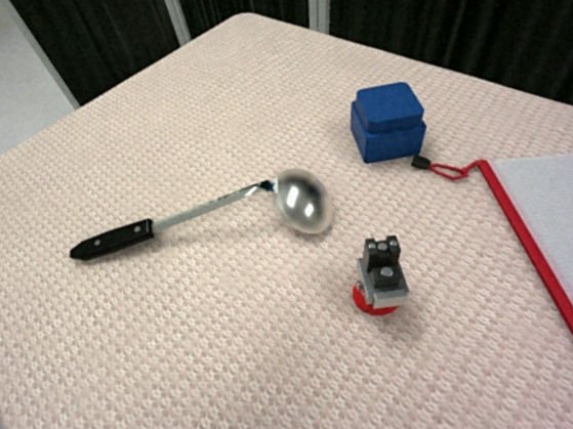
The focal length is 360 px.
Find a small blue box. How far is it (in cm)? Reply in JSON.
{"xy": [384, 125], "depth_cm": 33.9}
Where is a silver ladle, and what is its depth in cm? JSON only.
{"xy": [293, 194], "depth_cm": 32.0}
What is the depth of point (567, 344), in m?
0.245
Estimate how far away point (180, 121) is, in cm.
46.7
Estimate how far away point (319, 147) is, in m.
0.399
